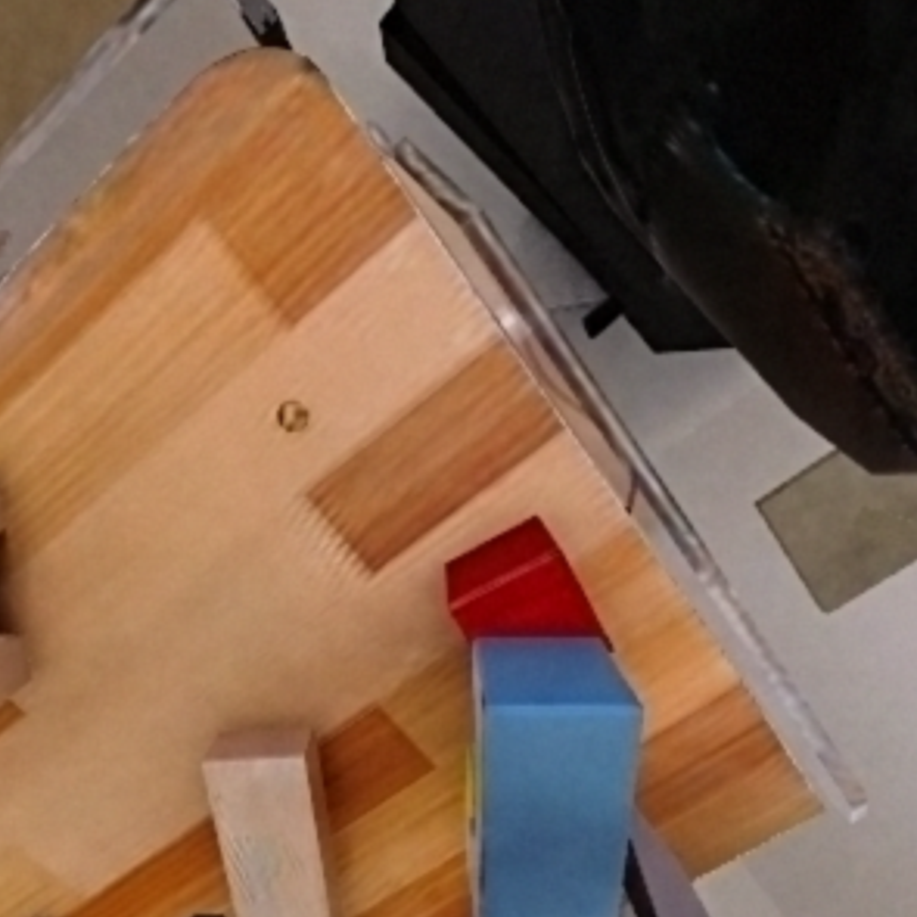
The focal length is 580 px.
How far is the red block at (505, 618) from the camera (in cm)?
12.9
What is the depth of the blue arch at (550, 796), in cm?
11.0
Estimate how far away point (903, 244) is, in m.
0.211
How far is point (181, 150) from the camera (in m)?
0.127
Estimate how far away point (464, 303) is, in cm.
13.7
